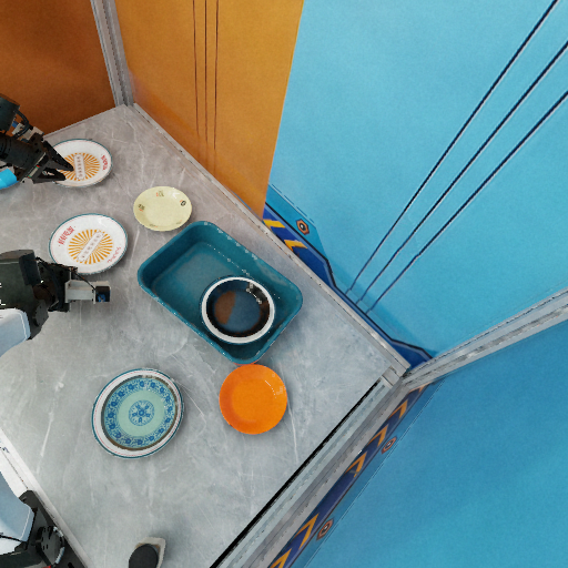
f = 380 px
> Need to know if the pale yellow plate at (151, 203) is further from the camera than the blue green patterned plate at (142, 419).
Yes.
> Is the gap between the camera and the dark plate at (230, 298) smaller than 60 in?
Yes.
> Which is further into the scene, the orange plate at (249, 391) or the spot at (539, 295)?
The orange plate at (249, 391).
